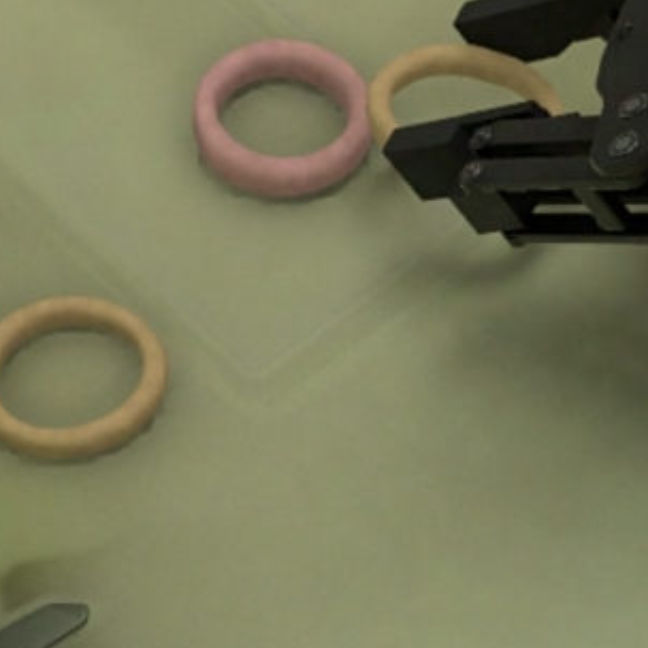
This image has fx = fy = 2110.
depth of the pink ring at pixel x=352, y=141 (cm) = 47.1
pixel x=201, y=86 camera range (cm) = 47.9
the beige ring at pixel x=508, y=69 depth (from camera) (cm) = 45.4
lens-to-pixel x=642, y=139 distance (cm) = 37.1
